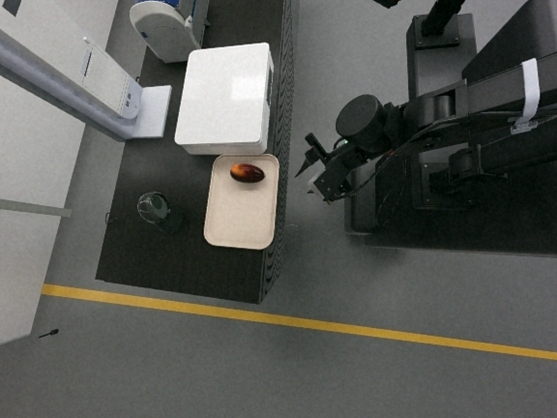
camera depth of the dark red mango at (250, 170): 59.3 cm
the scale weighing plate at (226, 76) range from camera: 62.7 cm
the dark red mango at (250, 170) ↔ the terminal at (59, 59) distance: 60.9 cm
the barcode scanner at (157, 202) distance from lens: 55.4 cm
the terminal at (59, 59) distance from lens: 47.8 cm
